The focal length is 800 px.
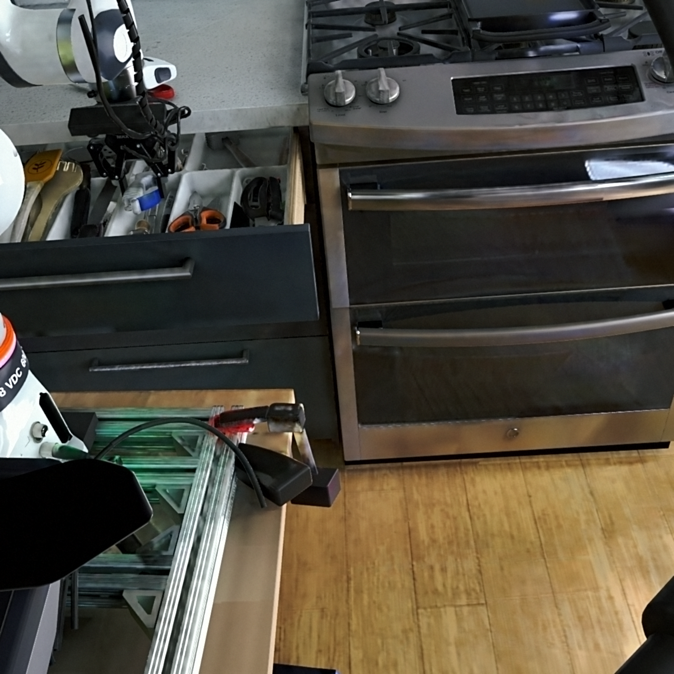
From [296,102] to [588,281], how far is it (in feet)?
2.108

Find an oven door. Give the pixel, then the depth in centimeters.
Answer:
(515,378), 168.4 centimeters

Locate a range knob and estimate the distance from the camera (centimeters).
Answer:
(378, 86), 125.1 centimeters

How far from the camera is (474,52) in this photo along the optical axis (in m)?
1.326

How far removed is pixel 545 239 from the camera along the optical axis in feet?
4.770

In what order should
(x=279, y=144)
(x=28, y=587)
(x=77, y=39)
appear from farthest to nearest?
1. (x=279, y=144)
2. (x=77, y=39)
3. (x=28, y=587)

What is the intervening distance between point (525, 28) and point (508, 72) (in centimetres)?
11.8

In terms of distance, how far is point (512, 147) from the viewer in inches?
49.67

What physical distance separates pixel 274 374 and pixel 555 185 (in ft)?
2.394

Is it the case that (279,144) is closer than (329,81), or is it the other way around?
(329,81)

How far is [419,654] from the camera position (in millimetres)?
1528

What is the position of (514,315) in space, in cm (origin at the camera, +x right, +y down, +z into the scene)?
(34.9, -4.2, 157.1)

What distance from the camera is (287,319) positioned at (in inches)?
47.72

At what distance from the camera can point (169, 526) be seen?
2.765 feet

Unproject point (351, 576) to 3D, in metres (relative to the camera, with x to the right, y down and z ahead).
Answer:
(0.030, 0.498, 1.667)

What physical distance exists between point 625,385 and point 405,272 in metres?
0.573

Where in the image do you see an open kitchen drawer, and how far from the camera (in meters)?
[53, 277], 1.118 meters

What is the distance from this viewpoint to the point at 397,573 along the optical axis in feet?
5.461

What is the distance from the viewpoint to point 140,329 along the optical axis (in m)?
1.221
